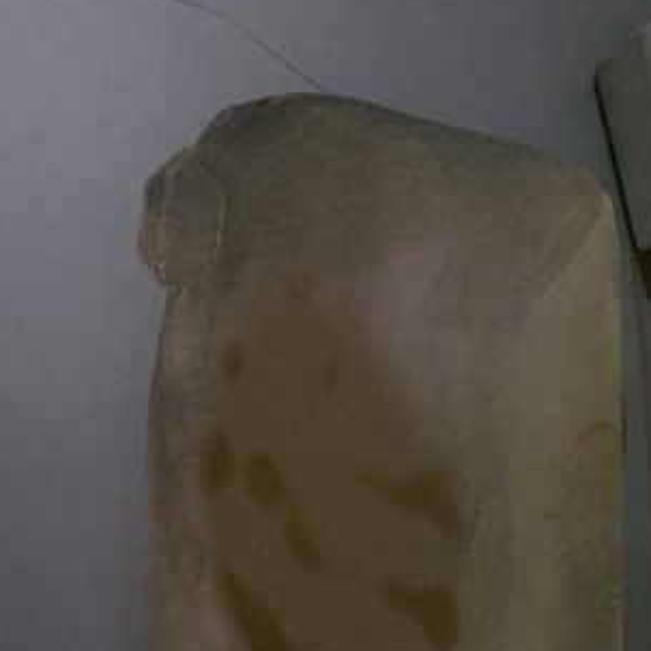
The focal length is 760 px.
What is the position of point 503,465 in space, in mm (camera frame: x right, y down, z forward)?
(29, 23, 118)

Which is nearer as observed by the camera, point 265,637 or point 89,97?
point 265,637

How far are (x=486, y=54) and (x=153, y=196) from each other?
0.124 m

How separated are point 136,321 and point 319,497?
0.275 ft

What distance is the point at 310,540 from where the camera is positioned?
0.392ft

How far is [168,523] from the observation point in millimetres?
131

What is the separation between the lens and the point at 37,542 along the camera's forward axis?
0.563ft

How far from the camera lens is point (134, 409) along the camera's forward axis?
18.2cm

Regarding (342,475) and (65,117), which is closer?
(342,475)

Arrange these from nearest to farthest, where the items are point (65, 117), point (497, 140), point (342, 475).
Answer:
point (342, 475) < point (497, 140) < point (65, 117)

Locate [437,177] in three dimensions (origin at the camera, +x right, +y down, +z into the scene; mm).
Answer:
(19, -24, 130)

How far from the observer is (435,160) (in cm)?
13.1

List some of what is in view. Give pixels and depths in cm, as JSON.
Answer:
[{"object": "pale yellow package", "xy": [377, 439], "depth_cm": 11.7}]

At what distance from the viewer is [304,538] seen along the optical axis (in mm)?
120

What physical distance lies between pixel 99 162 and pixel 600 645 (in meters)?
0.153

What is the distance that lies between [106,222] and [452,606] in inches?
4.84

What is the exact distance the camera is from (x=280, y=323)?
0.129 metres

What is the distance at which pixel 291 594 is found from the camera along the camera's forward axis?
0.120 m
